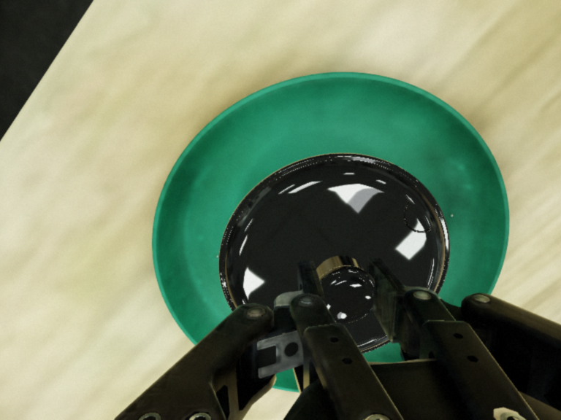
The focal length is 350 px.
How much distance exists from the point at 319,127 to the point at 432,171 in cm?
6.6

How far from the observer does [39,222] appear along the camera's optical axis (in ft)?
0.630

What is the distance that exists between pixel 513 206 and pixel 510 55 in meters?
0.083

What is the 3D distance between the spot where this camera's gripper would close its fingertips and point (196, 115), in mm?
107

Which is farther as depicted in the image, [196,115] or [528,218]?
[528,218]

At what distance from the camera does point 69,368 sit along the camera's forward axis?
0.229m

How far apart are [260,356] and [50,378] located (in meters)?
0.198

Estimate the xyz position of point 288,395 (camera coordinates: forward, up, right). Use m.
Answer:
(0.245, -0.131, 0.005)

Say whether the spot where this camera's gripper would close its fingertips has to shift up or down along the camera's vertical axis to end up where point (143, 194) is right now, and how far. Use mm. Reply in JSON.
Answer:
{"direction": "up", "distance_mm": 41}

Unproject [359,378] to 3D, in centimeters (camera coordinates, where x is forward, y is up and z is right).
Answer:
(7.7, -3.8, 1.7)

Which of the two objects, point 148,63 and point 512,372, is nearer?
point 512,372

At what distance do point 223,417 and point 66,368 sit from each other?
208mm

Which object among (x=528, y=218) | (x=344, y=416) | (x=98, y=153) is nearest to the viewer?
(x=344, y=416)

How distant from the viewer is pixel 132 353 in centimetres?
22.7

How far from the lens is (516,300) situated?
22.2 centimetres

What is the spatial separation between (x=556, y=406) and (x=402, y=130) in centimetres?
12.6

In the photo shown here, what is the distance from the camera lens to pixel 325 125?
0.576 feet

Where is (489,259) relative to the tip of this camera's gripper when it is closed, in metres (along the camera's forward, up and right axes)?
(0.023, 0.005, 0.087)

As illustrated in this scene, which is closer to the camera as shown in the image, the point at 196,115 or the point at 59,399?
the point at 196,115

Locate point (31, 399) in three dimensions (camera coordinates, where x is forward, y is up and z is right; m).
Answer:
(0.238, -0.128, -0.168)

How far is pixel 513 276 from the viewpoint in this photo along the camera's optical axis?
21.6 centimetres

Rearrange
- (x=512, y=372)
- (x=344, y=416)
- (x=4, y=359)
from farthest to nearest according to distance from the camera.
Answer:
(x=4, y=359)
(x=512, y=372)
(x=344, y=416)

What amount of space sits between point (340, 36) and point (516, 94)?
3.79 inches

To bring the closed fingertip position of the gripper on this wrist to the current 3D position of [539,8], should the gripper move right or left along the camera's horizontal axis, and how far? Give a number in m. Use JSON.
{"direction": "right", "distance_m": 0.093}

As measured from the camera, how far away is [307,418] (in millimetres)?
75

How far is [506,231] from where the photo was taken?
177 millimetres

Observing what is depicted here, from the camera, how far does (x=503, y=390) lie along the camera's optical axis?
0.239ft
